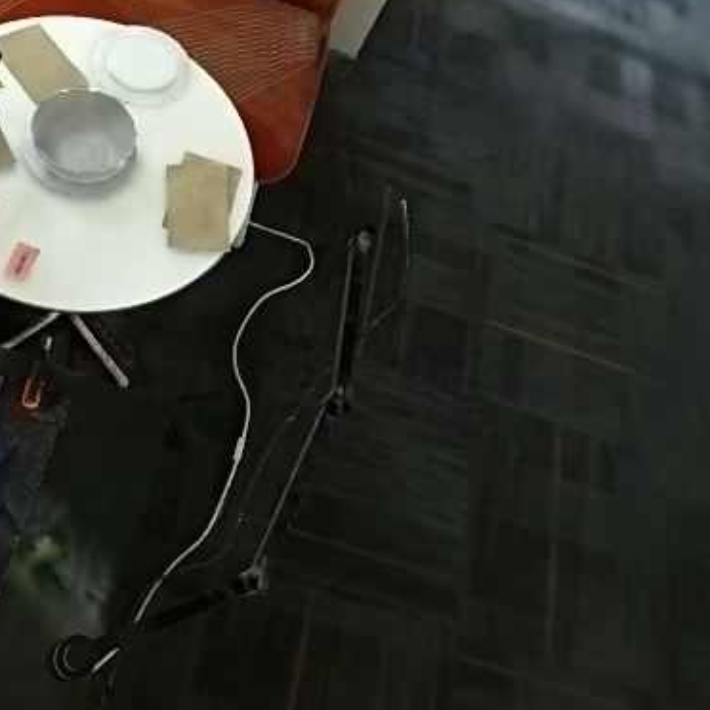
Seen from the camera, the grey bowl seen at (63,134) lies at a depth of 1.2m.
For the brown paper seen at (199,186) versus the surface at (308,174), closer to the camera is the brown paper seen at (199,186).
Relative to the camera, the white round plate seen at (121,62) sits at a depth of 1.3m.
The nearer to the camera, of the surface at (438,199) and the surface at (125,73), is the surface at (125,73).
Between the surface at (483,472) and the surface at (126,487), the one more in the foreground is the surface at (126,487).
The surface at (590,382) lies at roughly 2.4m from the camera.
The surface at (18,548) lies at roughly 1.0m from the camera.
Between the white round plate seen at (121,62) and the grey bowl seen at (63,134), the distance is 0.2m.
